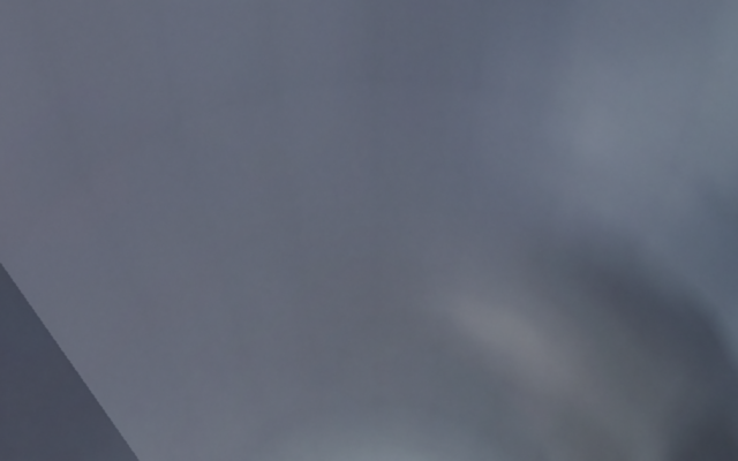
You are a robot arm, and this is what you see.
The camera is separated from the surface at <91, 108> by 5.3 centimetres.
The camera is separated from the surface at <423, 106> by 6.8 centimetres.
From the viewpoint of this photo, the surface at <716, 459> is 6.4 centimetres away.
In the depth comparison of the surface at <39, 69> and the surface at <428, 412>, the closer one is the surface at <39, 69>.
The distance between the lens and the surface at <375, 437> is 12.8 centimetres.
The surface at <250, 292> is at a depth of 8.6 centimetres.
